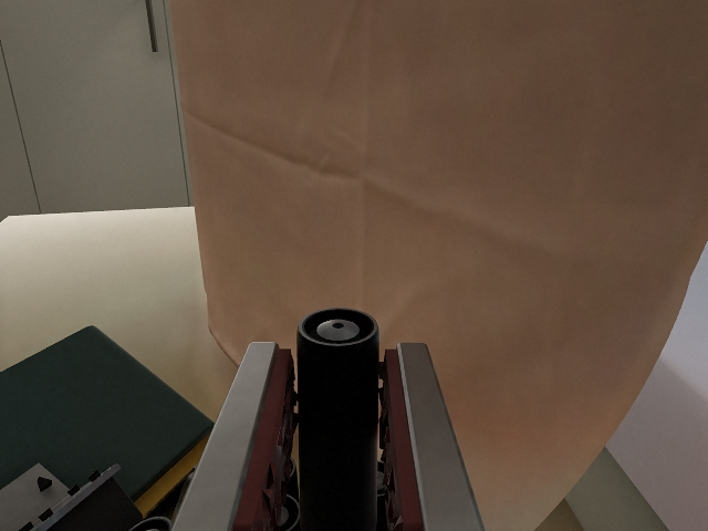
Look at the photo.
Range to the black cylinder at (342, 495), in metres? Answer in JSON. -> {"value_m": 0.097}
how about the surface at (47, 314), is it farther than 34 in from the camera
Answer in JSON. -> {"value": false}
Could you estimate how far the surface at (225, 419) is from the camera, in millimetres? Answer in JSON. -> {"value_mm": 76}
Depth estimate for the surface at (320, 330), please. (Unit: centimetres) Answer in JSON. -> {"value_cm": 9.2}
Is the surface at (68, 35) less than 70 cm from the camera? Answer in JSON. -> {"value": false}
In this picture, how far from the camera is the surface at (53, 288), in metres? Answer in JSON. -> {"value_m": 0.606}
